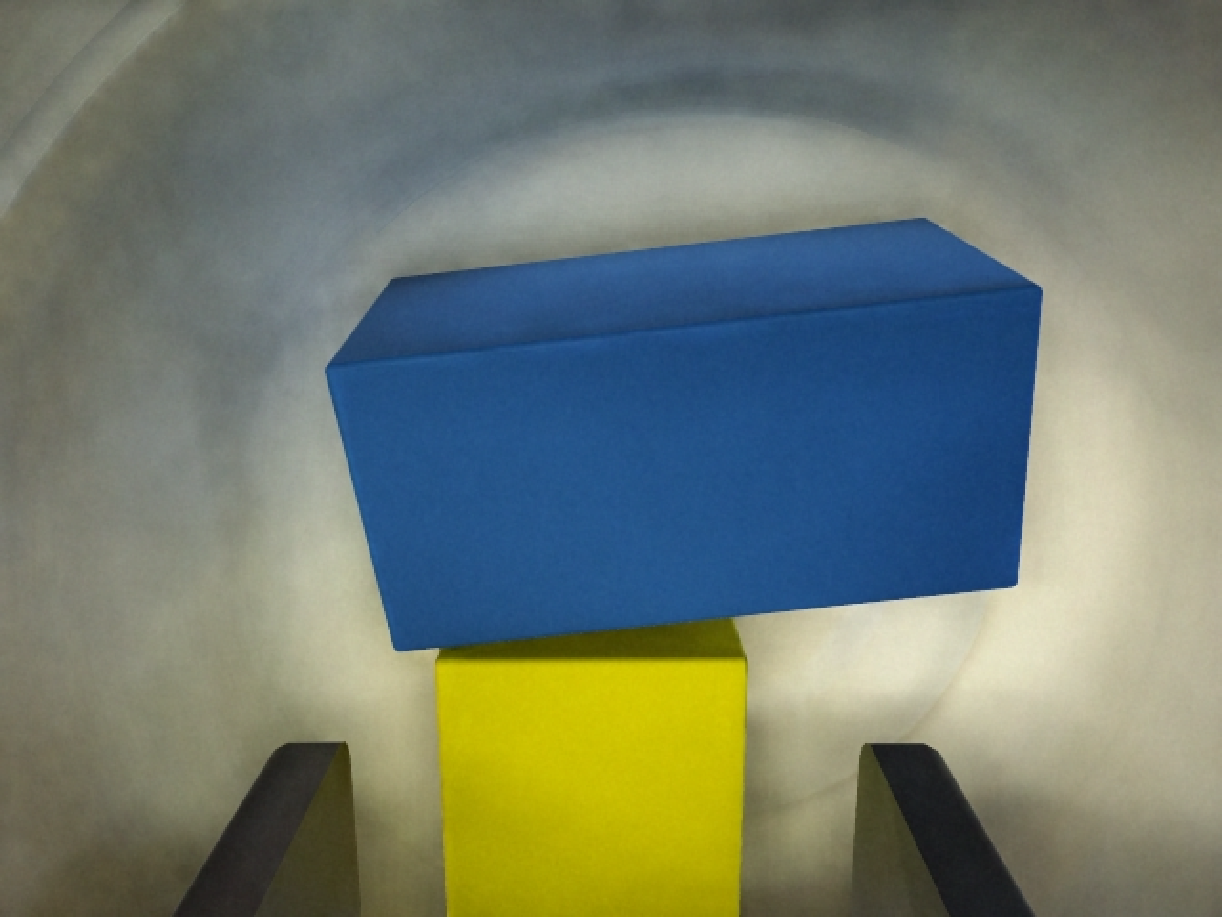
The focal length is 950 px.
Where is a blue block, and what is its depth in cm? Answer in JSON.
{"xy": [606, 421], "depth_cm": 8.1}
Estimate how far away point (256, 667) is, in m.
0.11
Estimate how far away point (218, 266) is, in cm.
9.1
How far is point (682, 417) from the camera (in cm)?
8.1
